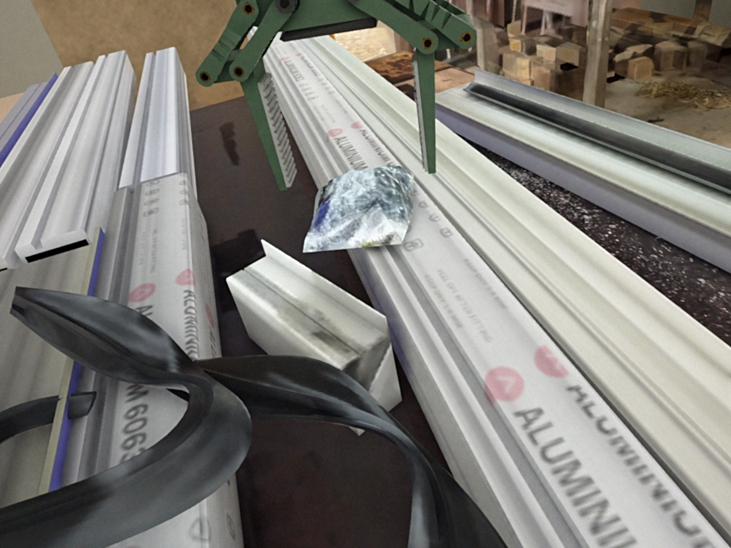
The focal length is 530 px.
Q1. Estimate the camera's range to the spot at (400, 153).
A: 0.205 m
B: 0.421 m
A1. B

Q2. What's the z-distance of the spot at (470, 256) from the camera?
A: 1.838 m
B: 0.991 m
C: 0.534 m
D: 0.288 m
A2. D

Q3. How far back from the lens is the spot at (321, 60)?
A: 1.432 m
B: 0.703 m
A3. B

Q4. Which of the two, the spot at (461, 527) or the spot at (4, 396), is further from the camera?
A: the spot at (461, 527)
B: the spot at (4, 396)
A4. B

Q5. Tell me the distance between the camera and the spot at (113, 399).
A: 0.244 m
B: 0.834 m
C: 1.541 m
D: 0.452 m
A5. A

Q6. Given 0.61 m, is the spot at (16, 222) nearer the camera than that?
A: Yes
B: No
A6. A

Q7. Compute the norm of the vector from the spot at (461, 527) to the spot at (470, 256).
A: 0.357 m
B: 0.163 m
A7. B

